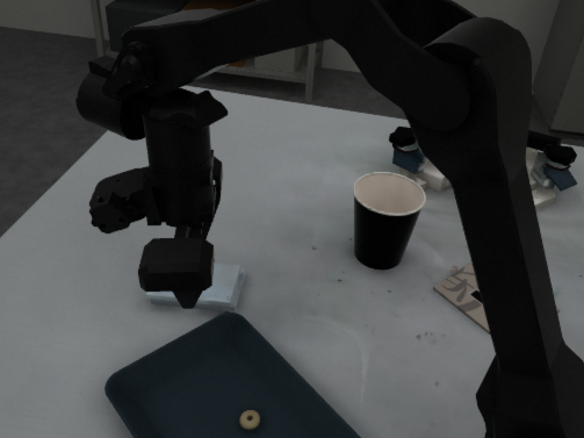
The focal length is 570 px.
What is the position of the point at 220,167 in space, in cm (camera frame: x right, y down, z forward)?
(-7.8, -5.6, 62.8)

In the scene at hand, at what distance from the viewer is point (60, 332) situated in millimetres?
621

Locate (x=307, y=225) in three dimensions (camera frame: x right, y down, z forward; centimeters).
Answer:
(2.1, 0.9, 78.3)

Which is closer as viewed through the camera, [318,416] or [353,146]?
[318,416]

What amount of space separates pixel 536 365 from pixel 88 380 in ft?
1.360

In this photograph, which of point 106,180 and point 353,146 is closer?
point 106,180

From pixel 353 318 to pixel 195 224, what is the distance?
222 mm

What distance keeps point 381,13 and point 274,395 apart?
0.381 meters

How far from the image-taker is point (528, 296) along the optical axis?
358 mm

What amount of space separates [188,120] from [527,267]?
0.282m

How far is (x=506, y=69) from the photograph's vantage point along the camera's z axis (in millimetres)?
305

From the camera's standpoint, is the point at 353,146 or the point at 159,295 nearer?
the point at 159,295

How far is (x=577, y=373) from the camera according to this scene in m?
0.409

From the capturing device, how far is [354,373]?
0.599m

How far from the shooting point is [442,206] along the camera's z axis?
0.837m

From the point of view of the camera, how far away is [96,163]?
0.874m

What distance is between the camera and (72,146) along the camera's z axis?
88.62 inches

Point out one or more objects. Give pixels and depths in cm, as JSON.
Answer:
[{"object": "black paper cup", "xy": [390, 228], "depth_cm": 66.9}]
